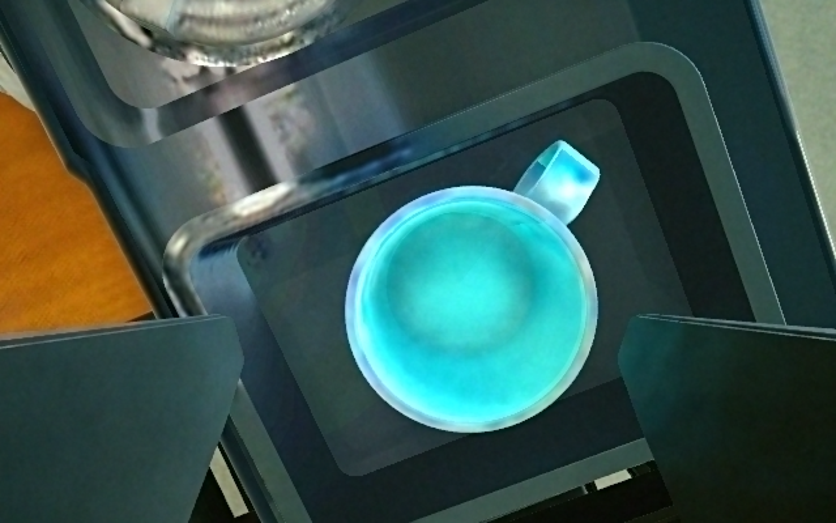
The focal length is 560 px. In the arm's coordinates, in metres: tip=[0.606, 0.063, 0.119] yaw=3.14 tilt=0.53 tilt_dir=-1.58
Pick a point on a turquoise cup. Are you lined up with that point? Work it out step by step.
Turquoise cup: at (499, 351)
Where the gripper would land: (425, 267)
Gap right in the picture ~ 0.023 m
Gap up in the picture ~ -0.024 m
Picture right, in the arm's axes = (cos(yaw), sin(yaw)) = (cos(3.14), sin(3.14)) = (-1.000, 0.002)
Picture up, in the arm's axes = (-sin(yaw), cos(yaw)) = (-0.002, -1.000)
Move = gap right * picture right + gap up * picture up = 0.023 * (-1.000, 0.002) + (-0.024) * (-0.002, -1.000) = (-0.023, 0.024) m
Target = tip + move = (0.606, 0.063) + (-0.023, 0.024) = (0.583, 0.087) m
Length of the move = sqrt((-0.023)**2 + 0.024**2) = 0.033 m
Lined up (within 0.02 m)? 0.033 >= 0.02, so no
